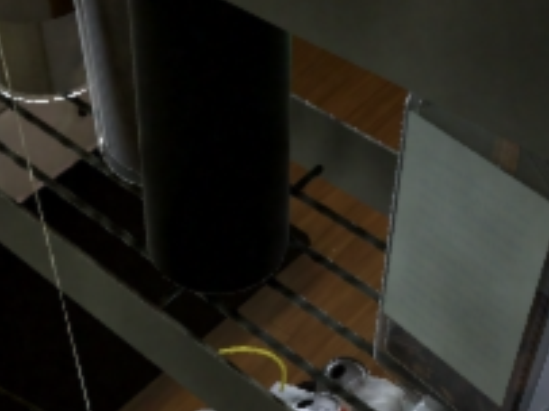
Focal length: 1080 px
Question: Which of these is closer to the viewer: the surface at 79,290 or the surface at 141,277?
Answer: the surface at 79,290

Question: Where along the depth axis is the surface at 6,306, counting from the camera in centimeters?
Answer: 202.2 cm

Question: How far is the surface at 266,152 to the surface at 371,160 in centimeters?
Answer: 5.8 cm

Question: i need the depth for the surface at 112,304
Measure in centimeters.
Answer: 26.6 cm

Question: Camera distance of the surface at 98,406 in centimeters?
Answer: 187.4 cm

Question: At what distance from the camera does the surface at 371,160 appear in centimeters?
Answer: 29.3 cm

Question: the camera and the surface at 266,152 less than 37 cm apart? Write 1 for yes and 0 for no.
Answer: 1

